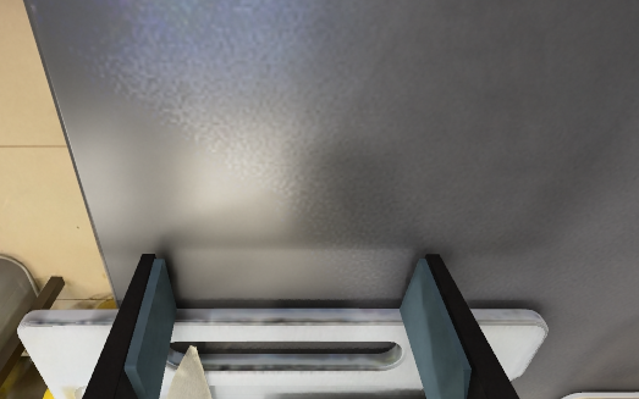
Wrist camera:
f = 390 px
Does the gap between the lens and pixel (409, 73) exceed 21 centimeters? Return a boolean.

false

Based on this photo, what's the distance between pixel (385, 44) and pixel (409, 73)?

1.0 centimeters

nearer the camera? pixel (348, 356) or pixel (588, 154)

pixel (588, 154)

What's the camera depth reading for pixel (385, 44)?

10.2 centimeters

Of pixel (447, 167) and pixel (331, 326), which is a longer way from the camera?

pixel (331, 326)

